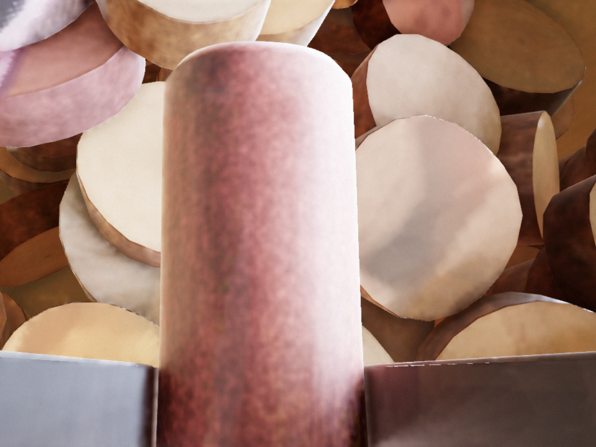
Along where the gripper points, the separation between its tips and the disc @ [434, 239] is 7.6 centimetres.
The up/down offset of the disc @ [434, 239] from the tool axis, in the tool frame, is 1.2 centimetres down.
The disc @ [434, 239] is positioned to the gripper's right.
